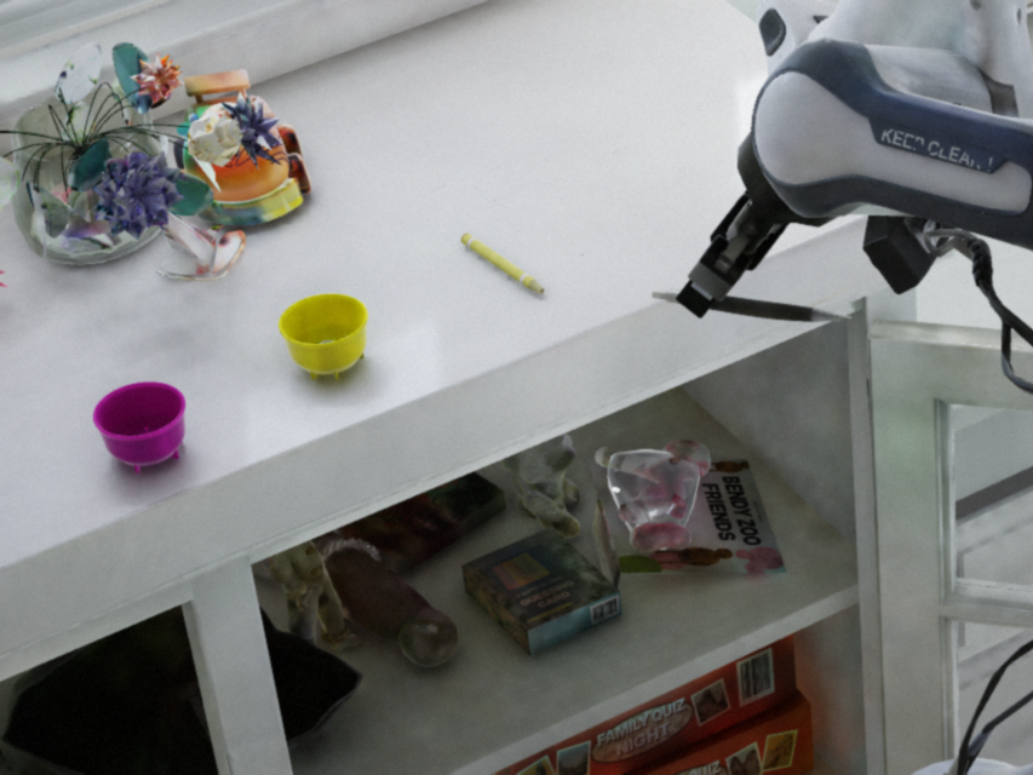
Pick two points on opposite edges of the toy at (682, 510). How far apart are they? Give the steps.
Actual span ≈ 14.5 cm
Edge pixels: (593, 518), (762, 503)
Span in the image = √((762 − 593)² + (518 − 503)²) = 170 px
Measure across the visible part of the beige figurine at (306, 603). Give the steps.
Actual span ≈ 4.2 cm
Edge pixels: (288, 612), (335, 590)
Span in the image = √((335 − 288)² + (612 − 590)²) = 52 px
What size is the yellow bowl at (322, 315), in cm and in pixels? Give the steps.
Actual span ≈ 5.5 cm
Edge pixels: (283, 336), (366, 336)
Span in the image = 366 − 283 = 83 px
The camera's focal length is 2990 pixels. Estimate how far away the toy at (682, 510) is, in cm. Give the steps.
Depth = focal length × actual span / span in the image = 2990 × 14.5 / 170 = 255.0 cm
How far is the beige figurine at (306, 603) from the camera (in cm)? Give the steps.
Depth = focal length × actual span / span in the image = 2990 × 4.2 / 52 = 241.5 cm
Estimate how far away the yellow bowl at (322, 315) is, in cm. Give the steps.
Depth = focal length × actual span / span in the image = 2990 × 5.5 / 83 = 198.1 cm
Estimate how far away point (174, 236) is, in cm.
209.9
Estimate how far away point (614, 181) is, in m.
2.157
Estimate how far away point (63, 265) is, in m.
2.126
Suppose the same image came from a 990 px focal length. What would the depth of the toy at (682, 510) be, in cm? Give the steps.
Depth = focal length × actual span / span in the image = 990 × 14.5 / 170 = 84.4 cm
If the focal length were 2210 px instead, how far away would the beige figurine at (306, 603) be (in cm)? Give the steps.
Depth = focal length × actual span / span in the image = 2210 × 4.2 / 52 = 178.5 cm
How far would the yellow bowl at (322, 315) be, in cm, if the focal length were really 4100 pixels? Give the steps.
Depth = focal length × actual span / span in the image = 4100 × 5.5 / 83 = 271.7 cm
